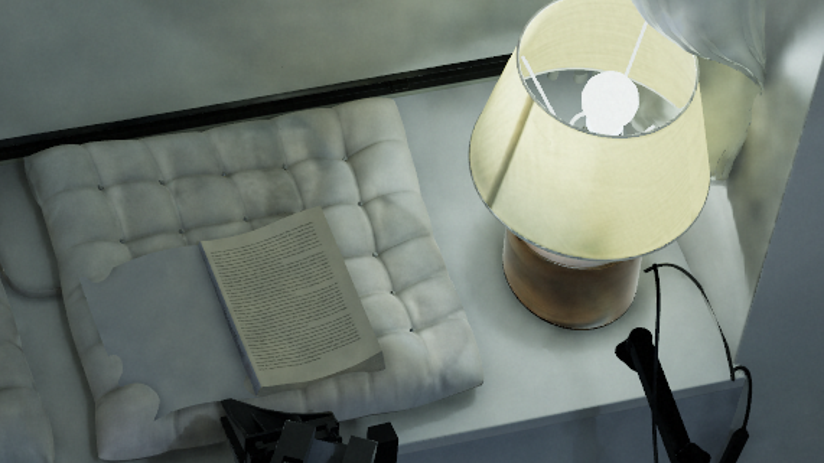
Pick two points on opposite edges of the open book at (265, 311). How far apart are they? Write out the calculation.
Actual size ≈ 27.6 cm
Opposite edges: (109, 356), (354, 286)
Size in the image = √((354 − 109)² + (356 − 286)²) = 255 px
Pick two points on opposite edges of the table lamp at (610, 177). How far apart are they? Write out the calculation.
Actual size ≈ 25.7 cm
Opposite edges: (493, 88), (684, 234)
Size in the image = √((684 − 493)² + (234 − 88)²) = 240 px
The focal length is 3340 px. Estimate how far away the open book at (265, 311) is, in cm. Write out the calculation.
Depth = focal length × actual size ÷ size in the image = 3340 × 27.6 ÷ 255 = 361.5 cm
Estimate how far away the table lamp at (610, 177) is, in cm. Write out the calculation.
Depth = focal length × actual size ÷ size in the image = 3340 × 25.7 ÷ 240 = 357.7 cm
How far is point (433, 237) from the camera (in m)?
3.722
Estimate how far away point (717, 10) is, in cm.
334.2
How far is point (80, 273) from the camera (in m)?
3.630
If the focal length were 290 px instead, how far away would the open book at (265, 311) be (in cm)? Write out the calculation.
Depth = focal length × actual size ÷ size in the image = 290 × 27.6 ÷ 255 = 31.4 cm
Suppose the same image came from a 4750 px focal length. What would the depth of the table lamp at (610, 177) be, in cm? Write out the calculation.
Depth = focal length × actual size ÷ size in the image = 4750 × 25.7 ÷ 240 = 508.6 cm
